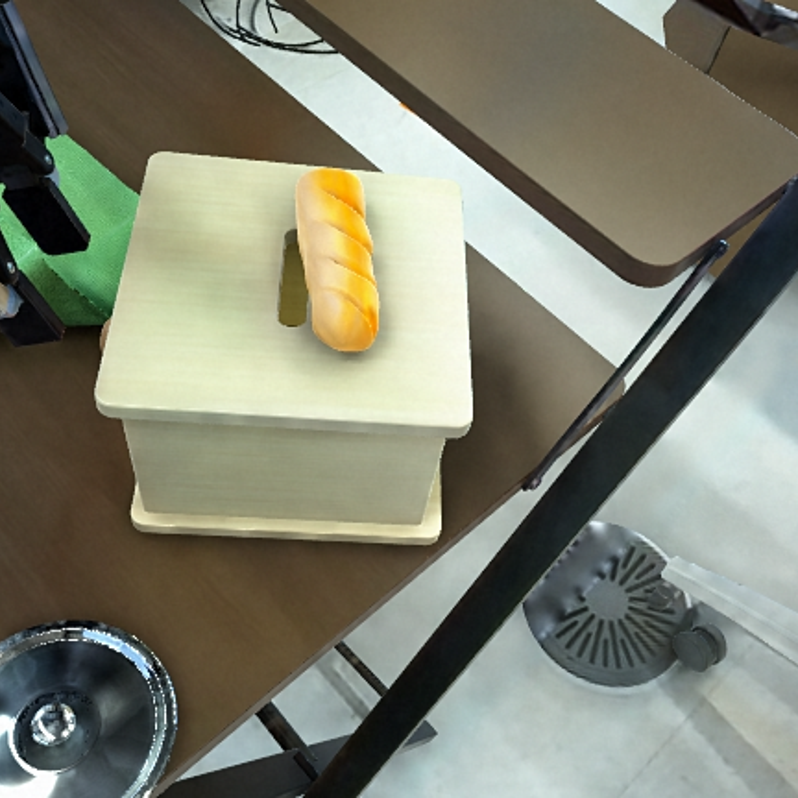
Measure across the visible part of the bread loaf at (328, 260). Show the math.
Real span ≈ 2.9 cm
Opposite edges: (303, 265), (371, 254)
Span in the image = √((371 − 303)² + (265 − 254)²) = 69 px
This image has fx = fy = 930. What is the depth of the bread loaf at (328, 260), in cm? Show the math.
Depth = focal length × real span / span in the image = 930 × 2.9 / 69 = 39.1 cm
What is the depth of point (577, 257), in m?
1.590
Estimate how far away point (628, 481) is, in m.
1.351
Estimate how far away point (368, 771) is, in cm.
64.7
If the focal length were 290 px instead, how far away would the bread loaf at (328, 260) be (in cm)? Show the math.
Depth = focal length × real span / span in the image = 290 × 2.9 / 69 = 12.2 cm
